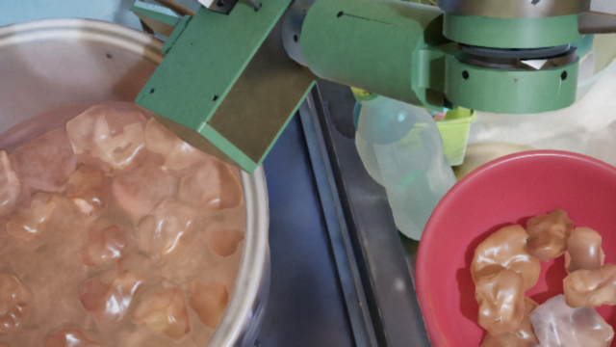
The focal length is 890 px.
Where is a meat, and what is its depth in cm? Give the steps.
Pixel: (94, 124)
Edge pixels: (66, 132), (206, 155)
Span in pixels = √((206 - 66)² + (155 - 132)²) = 142 px
True span ≈ 11.5 cm
Depth = focal length × true span / span in pixels = 890 × 11.5 / 142 = 72.1 cm
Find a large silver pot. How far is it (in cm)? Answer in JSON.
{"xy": [43, 157], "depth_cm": 70.0}
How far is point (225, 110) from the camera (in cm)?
43.3
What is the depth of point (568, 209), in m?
0.72
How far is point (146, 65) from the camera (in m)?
0.62
